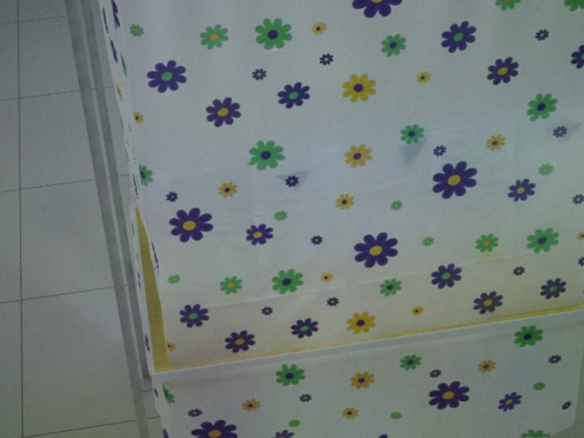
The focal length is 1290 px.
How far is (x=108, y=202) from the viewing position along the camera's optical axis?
8.381 ft

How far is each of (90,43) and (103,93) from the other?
0.500 ft

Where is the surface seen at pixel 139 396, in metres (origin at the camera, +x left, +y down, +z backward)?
(0.345, 0.400, -2.911)

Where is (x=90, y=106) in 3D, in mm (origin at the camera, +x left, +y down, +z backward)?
(375, -210, -2406)

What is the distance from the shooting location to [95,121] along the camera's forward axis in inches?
95.74

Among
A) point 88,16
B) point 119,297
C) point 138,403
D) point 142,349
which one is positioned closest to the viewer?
point 119,297

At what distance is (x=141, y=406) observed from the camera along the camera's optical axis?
2.935m

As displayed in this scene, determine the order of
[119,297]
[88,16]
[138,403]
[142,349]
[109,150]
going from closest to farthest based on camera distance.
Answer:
[119,297] < [138,403] < [88,16] < [109,150] < [142,349]

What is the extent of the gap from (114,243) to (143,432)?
1.896ft

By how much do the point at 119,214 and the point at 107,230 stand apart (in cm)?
93.2

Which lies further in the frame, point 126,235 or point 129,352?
point 126,235

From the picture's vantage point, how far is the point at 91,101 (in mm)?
2402

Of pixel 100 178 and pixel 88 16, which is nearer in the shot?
pixel 100 178

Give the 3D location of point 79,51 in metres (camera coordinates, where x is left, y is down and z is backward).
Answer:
(0.382, -0.302, -2.328)

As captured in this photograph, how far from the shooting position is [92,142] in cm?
245.8

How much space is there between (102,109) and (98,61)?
0.144m

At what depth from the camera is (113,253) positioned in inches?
103.78

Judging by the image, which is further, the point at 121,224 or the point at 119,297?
the point at 121,224

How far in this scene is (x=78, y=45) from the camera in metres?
2.319

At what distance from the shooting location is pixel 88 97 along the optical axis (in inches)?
94.15

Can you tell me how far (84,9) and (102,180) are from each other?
0.748 meters

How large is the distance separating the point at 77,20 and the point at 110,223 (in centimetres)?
46.8

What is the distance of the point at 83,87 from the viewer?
2.376 m
